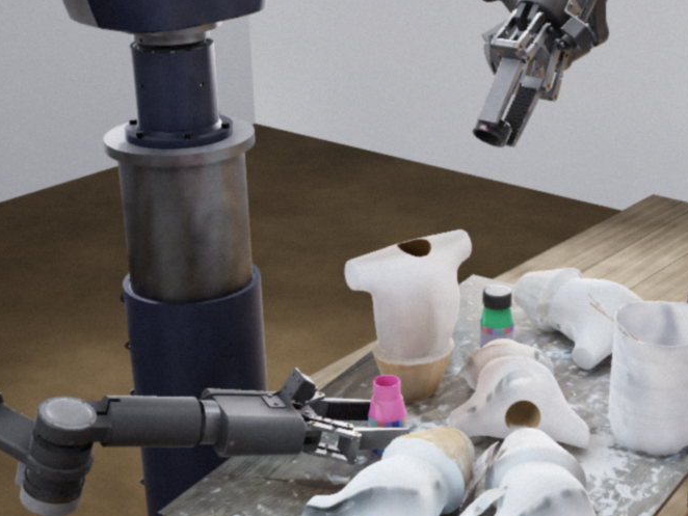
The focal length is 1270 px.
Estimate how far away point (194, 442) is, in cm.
121.8
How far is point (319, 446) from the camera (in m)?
1.273
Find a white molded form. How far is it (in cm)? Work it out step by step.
Position in the image: (406, 290)
Opposite edges: (402, 242), (445, 369)
Size in pixels = √((445 − 402)² + (369 − 242)²) = 134 px
True size ≈ 15.2 cm
Depth = focal length × true size / size in pixels = 1270 × 15.2 / 134 = 144.1 cm
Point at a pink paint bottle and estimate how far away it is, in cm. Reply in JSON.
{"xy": [387, 410], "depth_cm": 131.0}
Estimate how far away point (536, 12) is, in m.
1.236
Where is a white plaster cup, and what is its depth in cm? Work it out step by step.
Position in the image: (668, 373)
Opposite edges: (654, 454), (664, 302)
Size in pixels = √((664 − 654)² + (454 − 302)²) = 152 px
True size ≈ 16.1 cm
Depth = focal length × true size / size in pixels = 1270 × 16.1 / 152 = 134.5 cm
